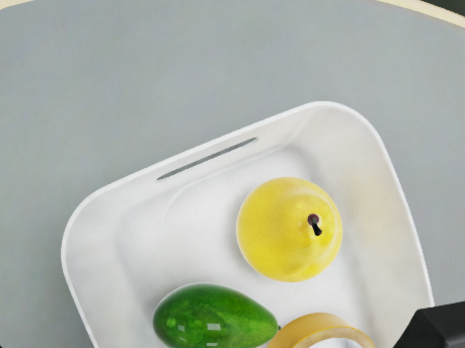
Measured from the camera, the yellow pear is 0.171 metres away.
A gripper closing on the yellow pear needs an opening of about 0.072 metres.
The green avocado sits 0.202 metres from the camera.
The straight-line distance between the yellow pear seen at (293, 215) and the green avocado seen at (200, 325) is 0.092 metres.
